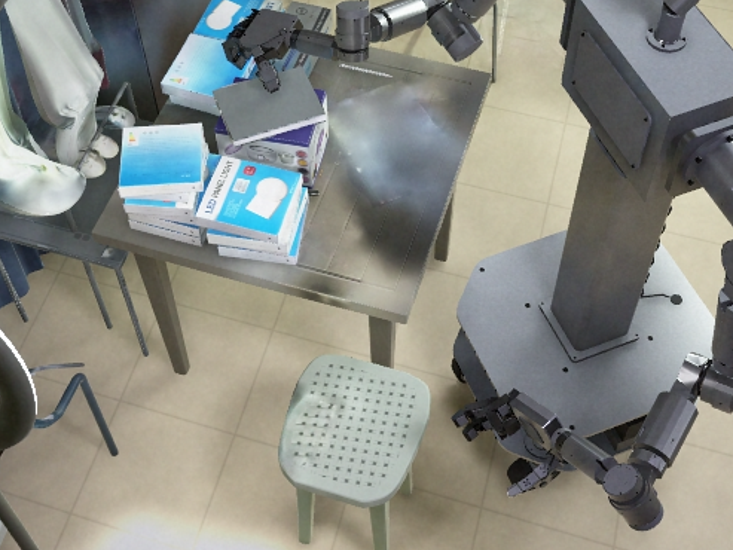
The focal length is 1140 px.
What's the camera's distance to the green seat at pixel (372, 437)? In camera coordinates, the green seat at pixel (372, 437) has a depth of 2.43 metres.
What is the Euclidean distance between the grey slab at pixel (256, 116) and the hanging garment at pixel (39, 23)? As the crow flies, the grey slab at pixel (256, 116) to the hanging garment at pixel (39, 23) is 0.52 metres.
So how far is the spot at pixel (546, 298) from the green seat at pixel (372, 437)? distance from the spot at pixel (546, 298) to the green seat at pixel (372, 437) is roughly 0.58 metres
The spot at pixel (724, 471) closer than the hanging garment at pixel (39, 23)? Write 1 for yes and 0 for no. 0
